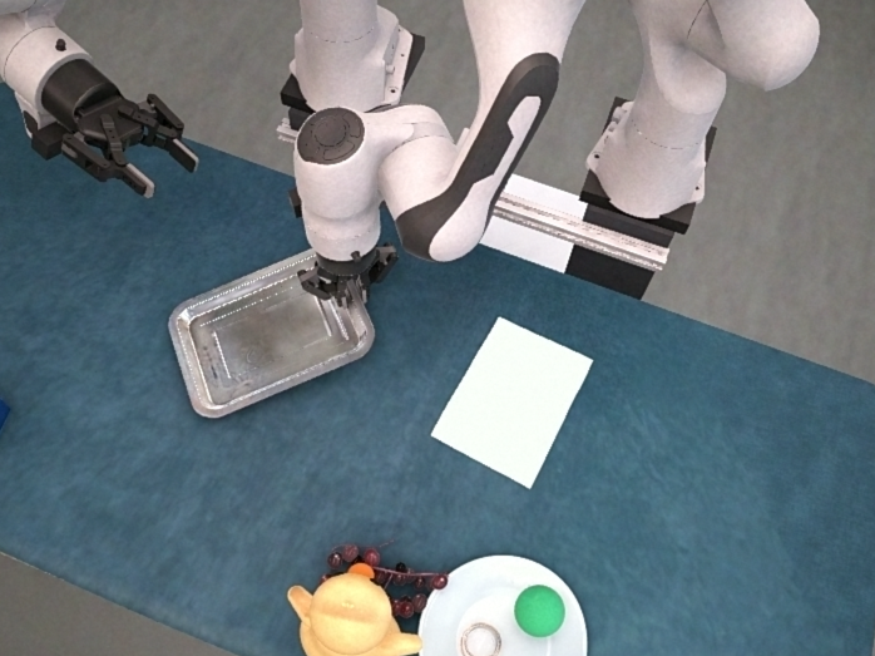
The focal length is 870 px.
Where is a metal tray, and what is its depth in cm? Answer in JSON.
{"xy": [272, 339], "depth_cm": 118.7}
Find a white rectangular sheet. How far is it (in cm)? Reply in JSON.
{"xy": [517, 413], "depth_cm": 118.2}
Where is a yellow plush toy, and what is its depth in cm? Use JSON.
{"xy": [370, 636], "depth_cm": 87.1}
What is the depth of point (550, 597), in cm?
101.8
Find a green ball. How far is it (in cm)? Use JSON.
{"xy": [534, 613], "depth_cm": 100.8}
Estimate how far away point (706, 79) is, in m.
1.12
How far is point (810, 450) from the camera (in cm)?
118.4
